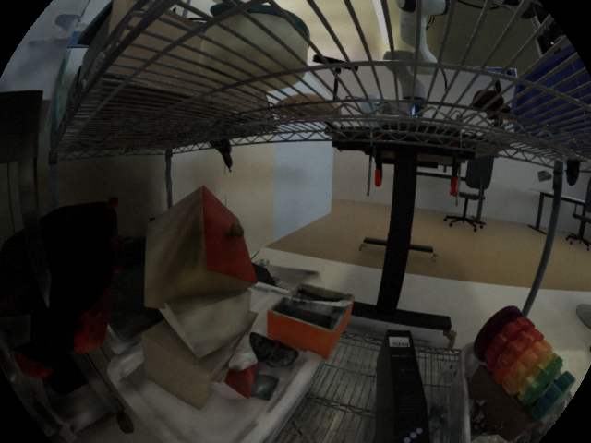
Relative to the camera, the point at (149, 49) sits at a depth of 11.0 centimeters.
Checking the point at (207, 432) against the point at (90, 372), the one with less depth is the point at (207, 432).
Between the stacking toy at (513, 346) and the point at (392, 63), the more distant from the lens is the stacking toy at (513, 346).
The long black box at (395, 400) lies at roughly 28.4 centimeters from the camera.
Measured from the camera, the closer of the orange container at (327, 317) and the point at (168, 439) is the point at (168, 439).
